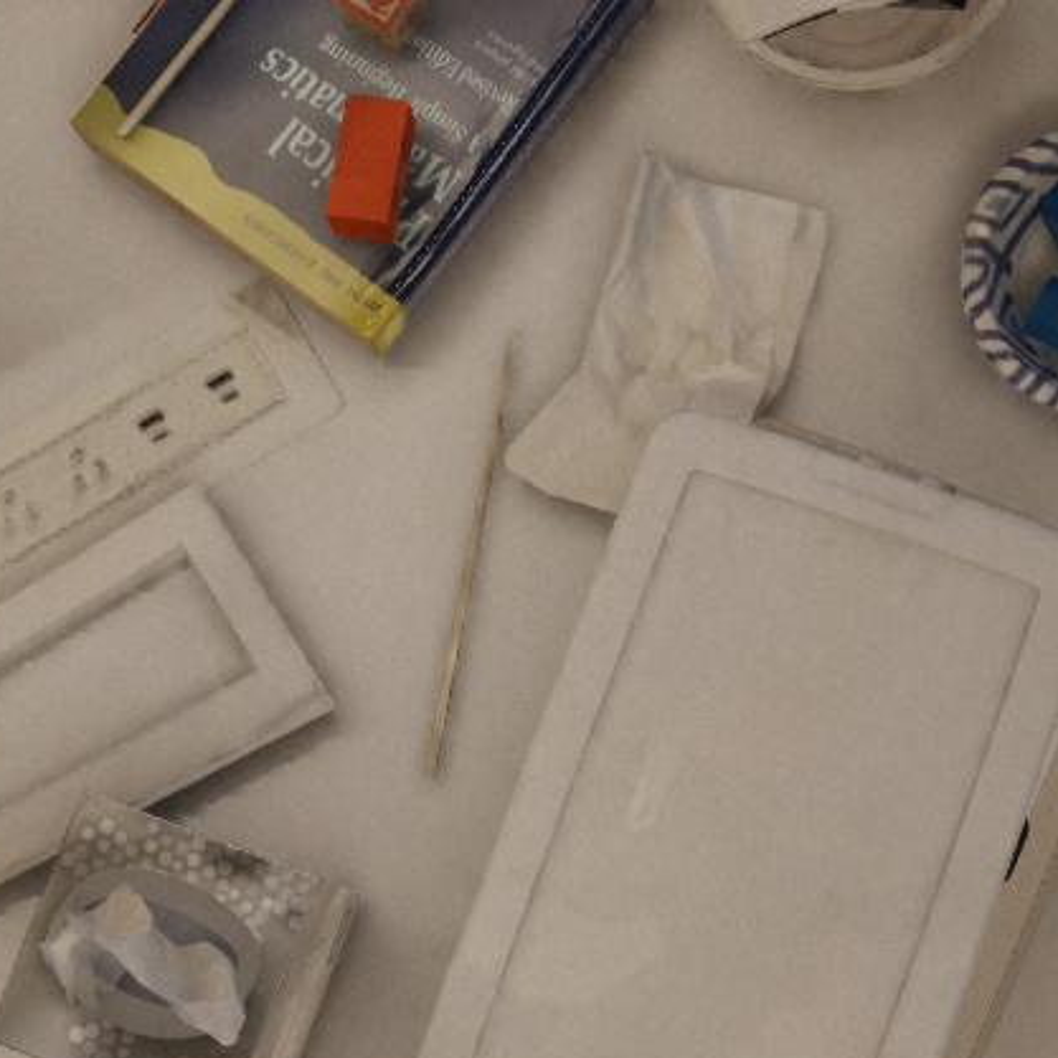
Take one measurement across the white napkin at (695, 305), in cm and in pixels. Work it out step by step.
True span ≈ 17.3 cm
Endpoints: (602, 509), (748, 190)
Span in pixels = √((748 - 602)² + (509 - 190)²) = 351 px
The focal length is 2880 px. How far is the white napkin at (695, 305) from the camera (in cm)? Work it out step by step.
Depth = focal length × true span / span in pixels = 2880 × 17.3 / 351 = 141.9 cm
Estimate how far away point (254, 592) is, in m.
1.337
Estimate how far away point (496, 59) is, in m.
1.357
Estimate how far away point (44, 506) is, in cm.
137.9
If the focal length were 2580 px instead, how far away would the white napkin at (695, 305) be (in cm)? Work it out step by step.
Depth = focal length × true span / span in pixels = 2580 × 17.3 / 351 = 127.2 cm
